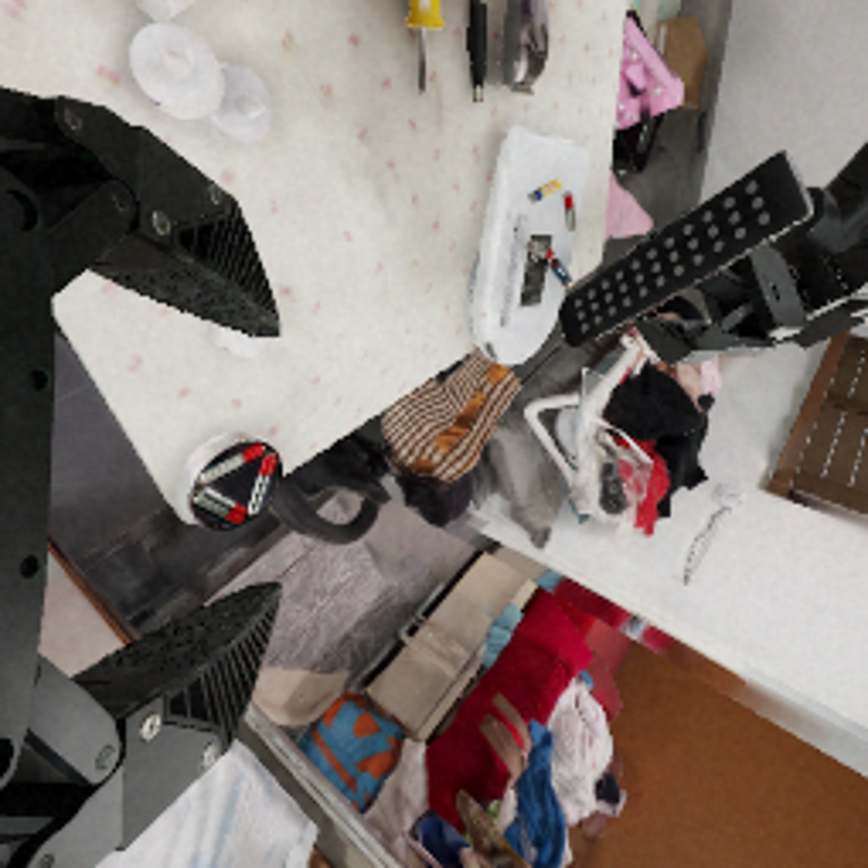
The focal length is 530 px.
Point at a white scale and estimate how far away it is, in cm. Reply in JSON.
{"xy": [502, 297], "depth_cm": 52.0}
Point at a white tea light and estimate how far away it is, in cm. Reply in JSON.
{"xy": [175, 76], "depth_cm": 24.4}
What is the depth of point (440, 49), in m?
0.399
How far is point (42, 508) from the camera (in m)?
0.071
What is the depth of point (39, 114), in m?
0.092
